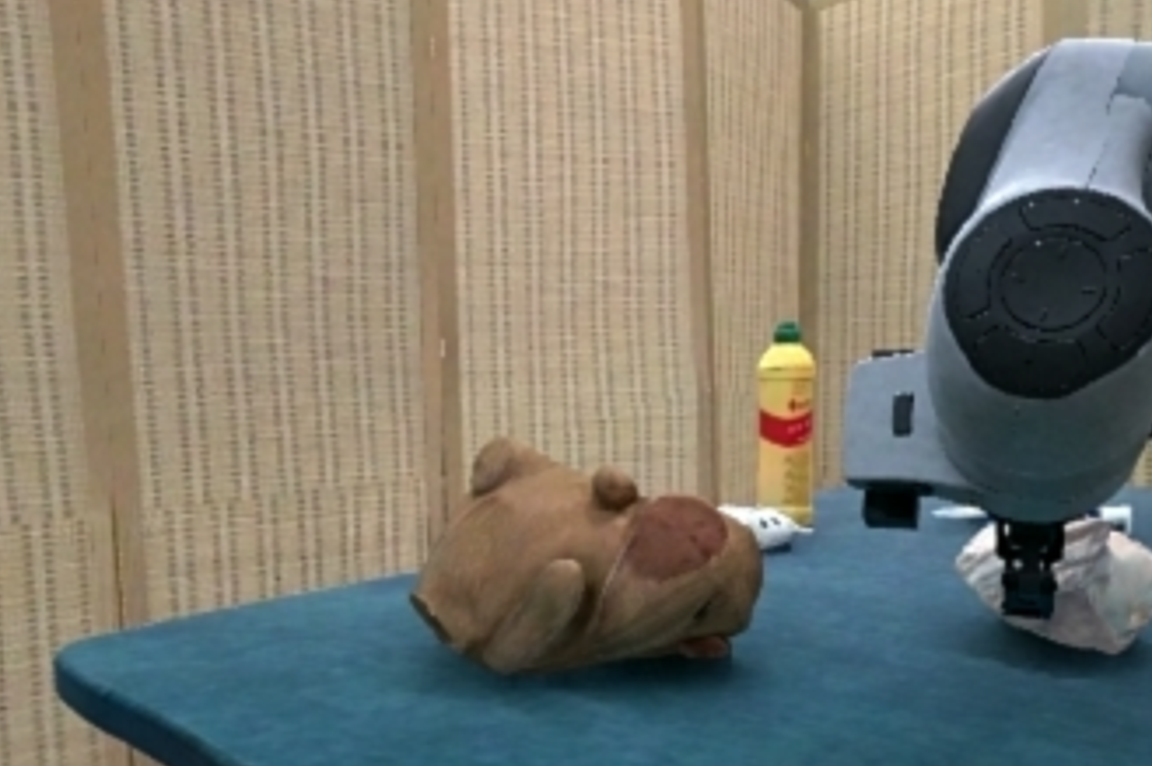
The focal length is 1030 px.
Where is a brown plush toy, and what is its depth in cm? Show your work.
Position in the image: (519, 561)
Endpoints: (441, 531), (745, 632)
Size in the image = sqrt((745 - 441)**2 + (632 - 531)**2) = 320 px
Actual size ~ 19.8 cm
Depth = focal length * actual size / size in the image = 1030 * 19.8 / 320 = 63.7 cm
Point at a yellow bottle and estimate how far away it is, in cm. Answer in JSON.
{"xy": [782, 421], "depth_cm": 115.3}
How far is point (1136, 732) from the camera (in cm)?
53.8
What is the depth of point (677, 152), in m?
1.744
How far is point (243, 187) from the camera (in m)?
1.426
